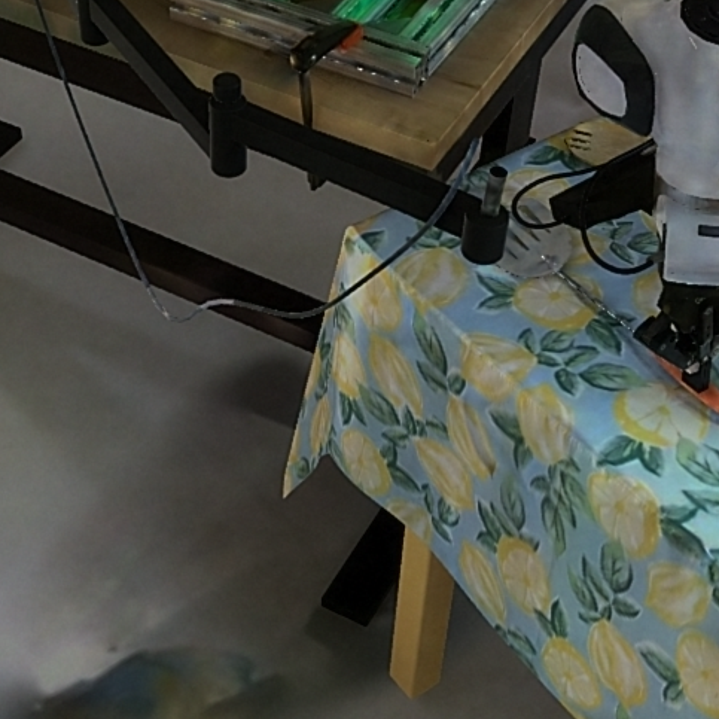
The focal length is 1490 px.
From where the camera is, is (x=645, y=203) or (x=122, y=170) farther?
(x=122, y=170)

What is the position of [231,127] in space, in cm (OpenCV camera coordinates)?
(-8.7, -15.8, 101.3)

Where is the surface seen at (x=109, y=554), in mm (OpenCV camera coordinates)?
(-346, 270, 2050)

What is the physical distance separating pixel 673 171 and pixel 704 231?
4.9cm

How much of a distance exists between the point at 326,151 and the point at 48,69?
693 mm

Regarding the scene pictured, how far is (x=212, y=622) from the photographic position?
6.496ft

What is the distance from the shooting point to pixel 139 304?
2.400 metres

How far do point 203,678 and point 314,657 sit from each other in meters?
0.148

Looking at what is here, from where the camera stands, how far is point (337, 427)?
1565 mm

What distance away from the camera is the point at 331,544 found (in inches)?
81.94

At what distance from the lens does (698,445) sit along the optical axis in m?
1.224

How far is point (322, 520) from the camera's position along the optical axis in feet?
6.922

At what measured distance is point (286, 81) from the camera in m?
1.448

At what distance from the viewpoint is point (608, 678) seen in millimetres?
1319

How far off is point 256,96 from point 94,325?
985mm

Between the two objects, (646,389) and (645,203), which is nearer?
(645,203)

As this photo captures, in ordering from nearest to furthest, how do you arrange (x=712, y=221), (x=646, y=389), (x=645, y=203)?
1. (x=712, y=221)
2. (x=645, y=203)
3. (x=646, y=389)

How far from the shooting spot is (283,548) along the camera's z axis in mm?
2072

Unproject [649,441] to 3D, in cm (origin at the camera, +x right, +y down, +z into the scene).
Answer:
(23.7, 6.7, 122.5)

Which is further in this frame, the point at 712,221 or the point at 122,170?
the point at 122,170

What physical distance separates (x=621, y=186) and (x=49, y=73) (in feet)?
2.288

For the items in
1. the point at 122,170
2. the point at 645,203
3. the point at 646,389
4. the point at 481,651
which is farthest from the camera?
the point at 122,170

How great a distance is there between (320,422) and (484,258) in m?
0.663
